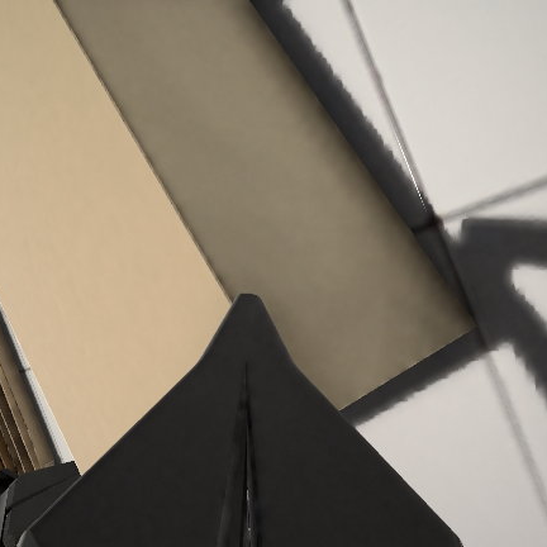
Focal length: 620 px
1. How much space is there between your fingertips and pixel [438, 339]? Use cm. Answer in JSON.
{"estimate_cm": 5.3}
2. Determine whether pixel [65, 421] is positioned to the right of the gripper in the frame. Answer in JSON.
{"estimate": false}
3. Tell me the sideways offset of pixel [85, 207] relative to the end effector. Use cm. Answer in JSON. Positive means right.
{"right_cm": -4.7}
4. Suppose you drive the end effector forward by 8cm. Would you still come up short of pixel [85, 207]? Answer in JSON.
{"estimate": false}
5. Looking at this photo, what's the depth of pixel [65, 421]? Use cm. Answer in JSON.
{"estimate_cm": 25.2}
